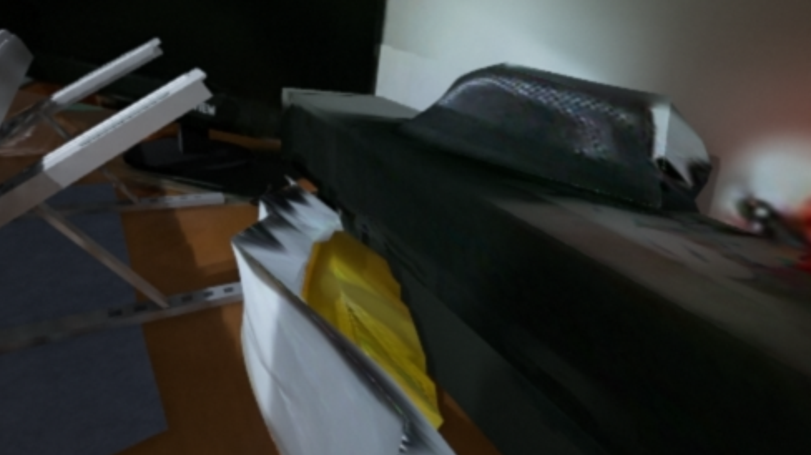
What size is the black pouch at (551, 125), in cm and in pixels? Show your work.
True span ≈ 13.7 cm
Opposite edges: (438, 99), (710, 162)
Apparent span = √((710 − 438)² + (162 − 99)²) = 279 px
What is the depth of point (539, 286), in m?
0.14
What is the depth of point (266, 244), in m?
0.17
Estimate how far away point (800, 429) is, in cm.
9.0
